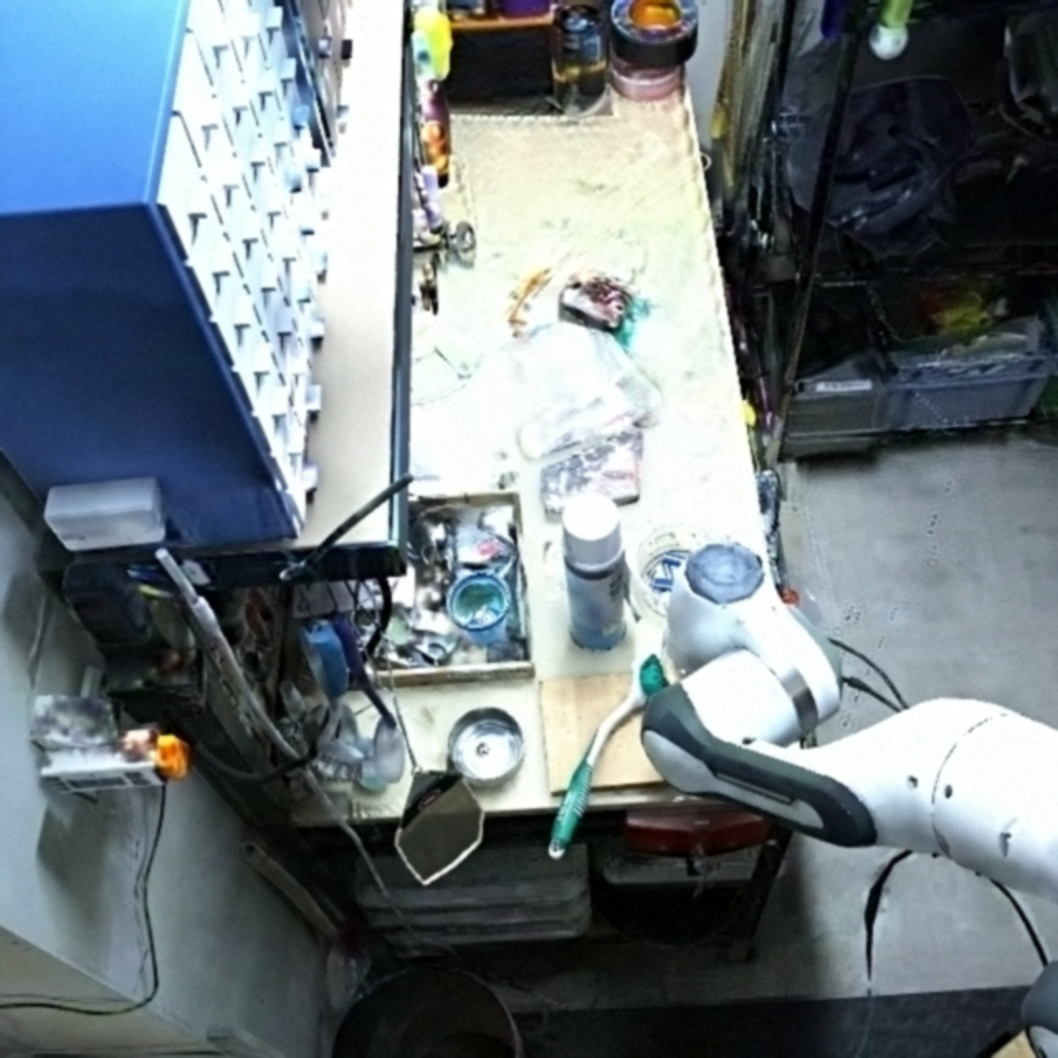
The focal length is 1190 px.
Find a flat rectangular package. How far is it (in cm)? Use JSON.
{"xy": [559, 478], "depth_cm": 154.9}
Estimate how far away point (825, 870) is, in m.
2.184
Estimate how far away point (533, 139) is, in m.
1.924
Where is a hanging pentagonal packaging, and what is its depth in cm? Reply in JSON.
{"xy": [432, 830], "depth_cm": 130.7}
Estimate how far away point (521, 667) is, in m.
1.399
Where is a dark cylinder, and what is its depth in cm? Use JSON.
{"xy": [577, 93], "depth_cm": 190.1}
